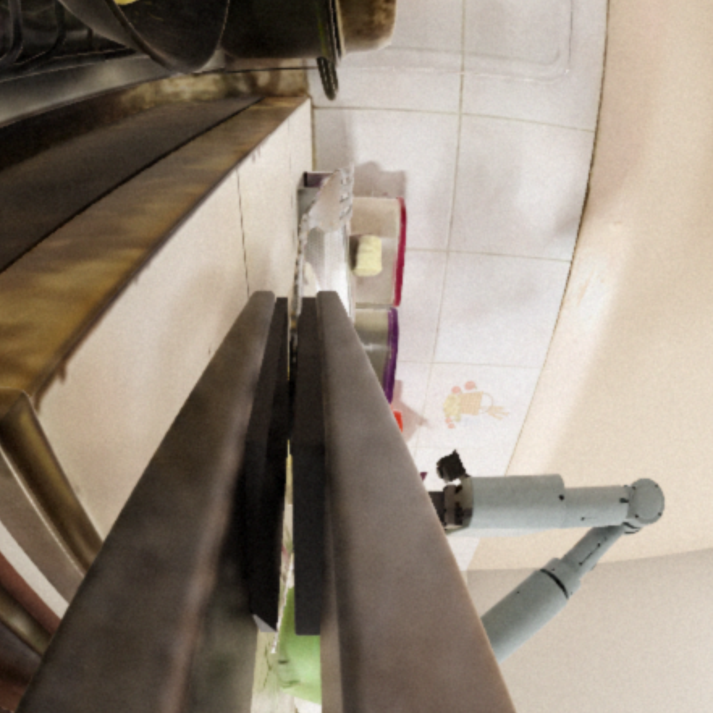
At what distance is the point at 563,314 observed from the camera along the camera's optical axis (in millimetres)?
766

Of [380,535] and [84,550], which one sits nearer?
[380,535]

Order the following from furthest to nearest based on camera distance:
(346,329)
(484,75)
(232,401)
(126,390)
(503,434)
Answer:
1. (503,434)
2. (484,75)
3. (126,390)
4. (346,329)
5. (232,401)

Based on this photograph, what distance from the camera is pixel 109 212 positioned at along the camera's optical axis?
0.192 metres

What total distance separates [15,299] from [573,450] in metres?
1.024

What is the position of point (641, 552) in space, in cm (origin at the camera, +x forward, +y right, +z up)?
(121.5, 85.9, -57.4)

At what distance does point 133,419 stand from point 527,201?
646mm

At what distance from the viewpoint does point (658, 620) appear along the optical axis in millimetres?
1070

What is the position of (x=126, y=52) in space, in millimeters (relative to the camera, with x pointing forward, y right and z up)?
(236, -136, 188)

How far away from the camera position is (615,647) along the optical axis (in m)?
1.025

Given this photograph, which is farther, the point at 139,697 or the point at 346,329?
the point at 346,329

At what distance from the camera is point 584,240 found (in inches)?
27.07

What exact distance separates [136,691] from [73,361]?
0.362ft

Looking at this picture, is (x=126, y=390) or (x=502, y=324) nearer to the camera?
(x=126, y=390)

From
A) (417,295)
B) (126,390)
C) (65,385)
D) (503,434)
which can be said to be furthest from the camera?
(503,434)

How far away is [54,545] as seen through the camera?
10.2 centimetres

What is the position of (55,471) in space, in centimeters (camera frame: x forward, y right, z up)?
(9.8, -7.1, -2.8)

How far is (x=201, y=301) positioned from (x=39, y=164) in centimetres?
23.3

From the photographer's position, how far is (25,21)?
0.558ft

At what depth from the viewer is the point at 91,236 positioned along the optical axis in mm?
167

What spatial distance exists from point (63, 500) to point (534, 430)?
930mm

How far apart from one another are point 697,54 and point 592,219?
31.9 cm

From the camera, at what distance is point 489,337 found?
31.09 inches
